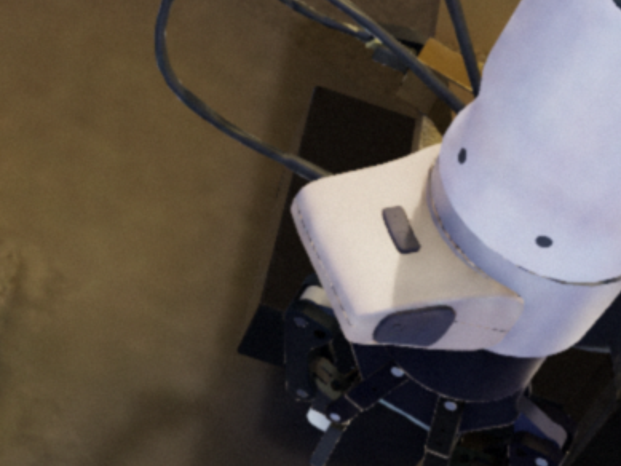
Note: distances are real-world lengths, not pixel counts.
Going straight from pixel x=53, y=146 to pixel x=126, y=169 covers 10 cm.
The distance between the lens and pixel x=281, y=45 is 236 cm.
Along the camera's viewing axis, pixel x=114, y=82 is 223 cm out.
The distance between the camera and pixel x=53, y=146 comes out to 213 cm.
In this image, the depth of pixel x=126, y=169 is roughly 214 cm.
Pixel x=53, y=243 appears at a camera distance of 203 cm.
